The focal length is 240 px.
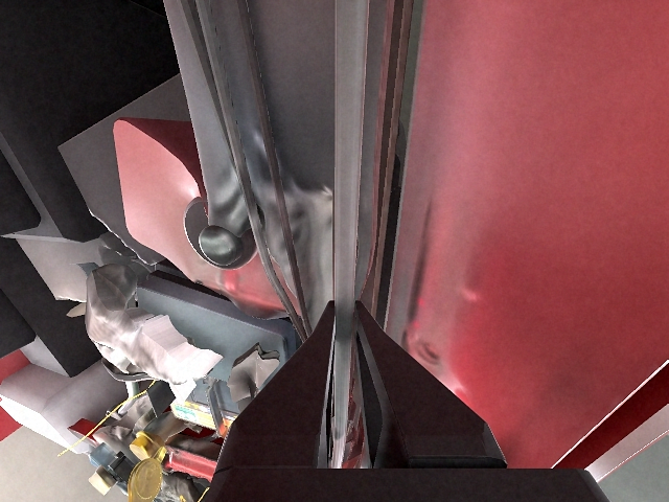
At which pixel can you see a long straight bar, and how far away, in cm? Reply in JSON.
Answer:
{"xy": [345, 22], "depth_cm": 6.1}

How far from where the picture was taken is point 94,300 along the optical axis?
0.757 ft

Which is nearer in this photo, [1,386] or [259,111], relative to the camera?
[259,111]

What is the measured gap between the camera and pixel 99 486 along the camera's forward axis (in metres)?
0.43

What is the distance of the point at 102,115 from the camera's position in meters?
0.45

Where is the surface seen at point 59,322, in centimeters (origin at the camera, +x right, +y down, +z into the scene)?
(-76.8, 20.0, 65.8)

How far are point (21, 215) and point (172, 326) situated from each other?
0.40m

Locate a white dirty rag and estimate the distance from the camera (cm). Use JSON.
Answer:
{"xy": [119, 323], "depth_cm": 23.1}

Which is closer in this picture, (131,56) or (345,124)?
(345,124)

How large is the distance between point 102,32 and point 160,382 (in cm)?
63.0

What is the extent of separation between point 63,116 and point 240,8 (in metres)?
0.53

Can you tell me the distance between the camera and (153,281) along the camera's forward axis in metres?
0.26

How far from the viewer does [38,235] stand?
1.464 ft

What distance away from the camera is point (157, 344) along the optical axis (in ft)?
0.76

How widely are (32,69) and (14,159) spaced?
14.2 centimetres

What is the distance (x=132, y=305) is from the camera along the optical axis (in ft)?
0.92

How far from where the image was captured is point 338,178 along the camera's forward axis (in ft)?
0.27

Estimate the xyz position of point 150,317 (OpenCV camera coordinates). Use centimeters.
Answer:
(-19.5, 7.0, 25.0)

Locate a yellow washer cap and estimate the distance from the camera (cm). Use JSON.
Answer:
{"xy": [145, 471], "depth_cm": 34.9}

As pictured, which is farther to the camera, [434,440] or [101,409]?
[101,409]
